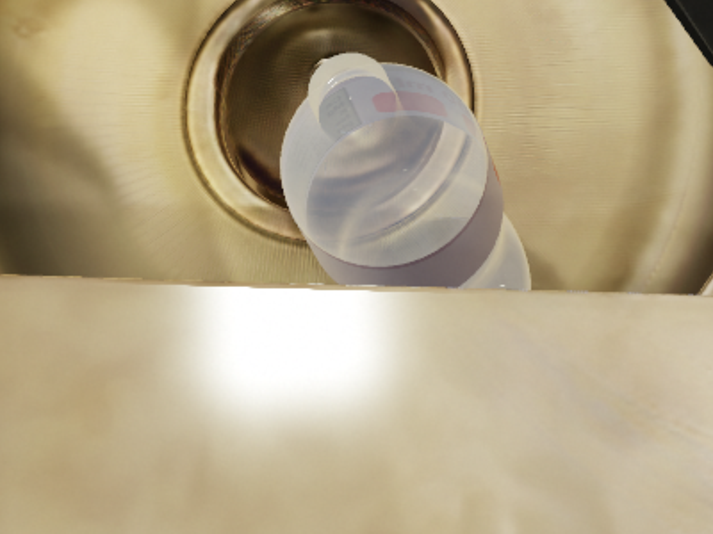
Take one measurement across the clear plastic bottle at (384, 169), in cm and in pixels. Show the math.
Physical span: about 7.3 cm
Edges: (280, 167), (496, 173)
Span in pixels = sqrt((496 - 280)^2 + (173 - 167)^2) = 216 px
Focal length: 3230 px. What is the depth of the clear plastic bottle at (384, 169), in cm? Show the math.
Depth = focal length * physical span / span in pixels = 3230 * 7.3 / 216 = 109.2 cm
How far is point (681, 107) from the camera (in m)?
1.23
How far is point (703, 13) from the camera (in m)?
0.89
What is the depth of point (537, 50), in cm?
124.4
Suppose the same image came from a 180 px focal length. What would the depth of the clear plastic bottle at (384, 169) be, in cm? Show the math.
Depth = focal length * physical span / span in pixels = 180 * 7.3 / 216 = 6.1 cm
